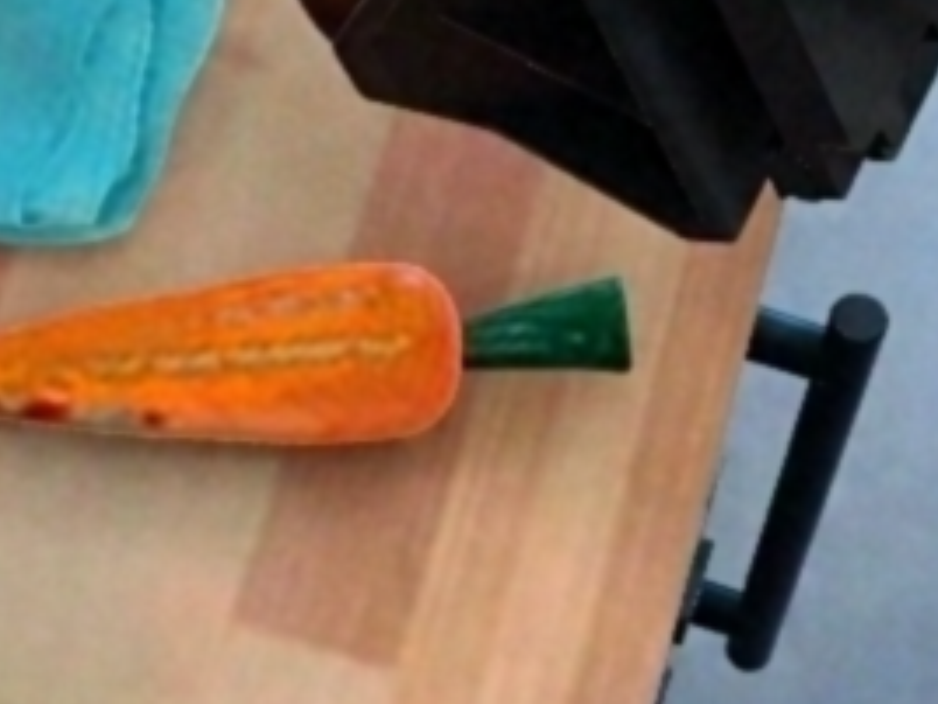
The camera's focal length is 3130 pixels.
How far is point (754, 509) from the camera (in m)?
1.153
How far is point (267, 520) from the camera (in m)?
0.559
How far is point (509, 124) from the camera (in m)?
0.470
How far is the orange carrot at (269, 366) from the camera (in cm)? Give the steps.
Physical size ≈ 2.9 cm
Edges: (263, 273), (274, 440)
Size in the image = √((274 - 263)² + (440 - 273)²) = 167 px
Depth = focal length · physical size / size in the image = 3130 · 2.9 / 167 = 54.4 cm
